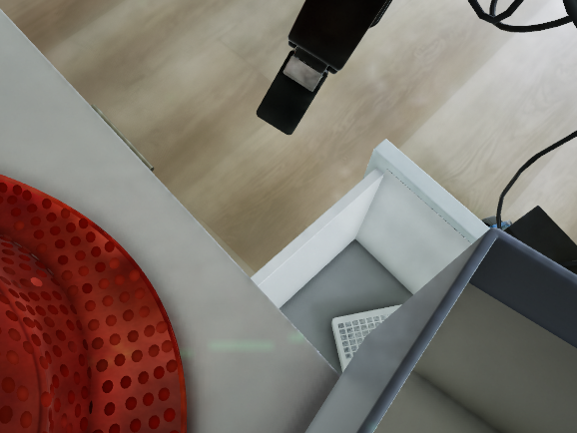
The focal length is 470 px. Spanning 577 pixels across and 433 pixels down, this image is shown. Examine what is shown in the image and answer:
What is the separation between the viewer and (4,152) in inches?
8.58

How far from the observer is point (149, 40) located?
1.011 meters

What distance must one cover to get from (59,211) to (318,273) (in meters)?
0.504

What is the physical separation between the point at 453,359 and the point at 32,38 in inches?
44.65

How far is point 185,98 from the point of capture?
95.6 centimetres

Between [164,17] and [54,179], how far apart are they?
94.2cm

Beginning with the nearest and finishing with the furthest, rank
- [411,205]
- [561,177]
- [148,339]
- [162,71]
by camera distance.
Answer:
1. [148,339]
2. [411,205]
3. [561,177]
4. [162,71]

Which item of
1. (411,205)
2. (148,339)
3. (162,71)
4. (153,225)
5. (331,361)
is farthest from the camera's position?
(162,71)

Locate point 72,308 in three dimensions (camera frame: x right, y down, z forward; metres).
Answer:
(-0.088, 0.037, 0.189)

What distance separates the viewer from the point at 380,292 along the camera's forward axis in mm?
671

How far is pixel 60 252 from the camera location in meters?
0.199

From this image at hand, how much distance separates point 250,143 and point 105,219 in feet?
2.391

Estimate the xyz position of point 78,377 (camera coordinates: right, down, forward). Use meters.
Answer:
(-0.078, 0.060, 0.173)

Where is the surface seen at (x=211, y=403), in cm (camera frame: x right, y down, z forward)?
(-3.0, 7.2, 17.9)

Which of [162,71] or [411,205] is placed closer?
[411,205]

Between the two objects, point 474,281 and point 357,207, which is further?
point 357,207

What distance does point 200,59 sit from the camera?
0.994 m

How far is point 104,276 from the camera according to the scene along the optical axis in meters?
0.196

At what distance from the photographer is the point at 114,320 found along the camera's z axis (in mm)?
189

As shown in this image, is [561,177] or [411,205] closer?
[411,205]

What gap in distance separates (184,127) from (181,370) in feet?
2.647

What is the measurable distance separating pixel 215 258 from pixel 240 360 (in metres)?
0.044

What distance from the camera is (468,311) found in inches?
4.66
